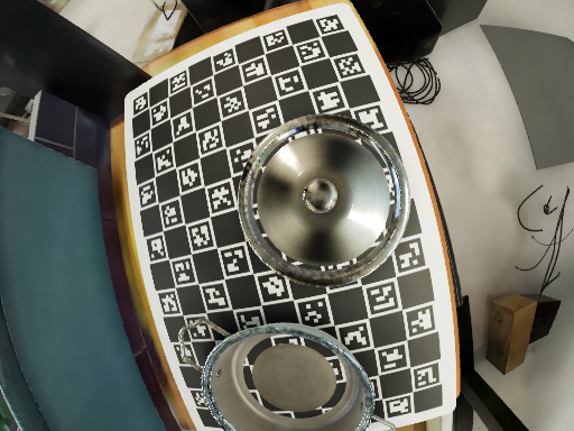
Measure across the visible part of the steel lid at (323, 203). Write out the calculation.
Real size ≈ 7.6 cm
Edges: (323, 132), (323, 266)
Size in pixels = 266 - 132 = 134 px
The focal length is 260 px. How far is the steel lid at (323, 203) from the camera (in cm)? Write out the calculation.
Depth = focal length × real size / size in pixels = 260 × 7.6 / 134 = 14.7 cm
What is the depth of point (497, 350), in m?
0.564
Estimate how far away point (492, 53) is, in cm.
65.7
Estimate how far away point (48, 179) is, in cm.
12.3
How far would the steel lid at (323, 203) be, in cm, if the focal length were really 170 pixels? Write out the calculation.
Depth = focal length × real size / size in pixels = 170 × 7.6 / 134 = 9.6 cm
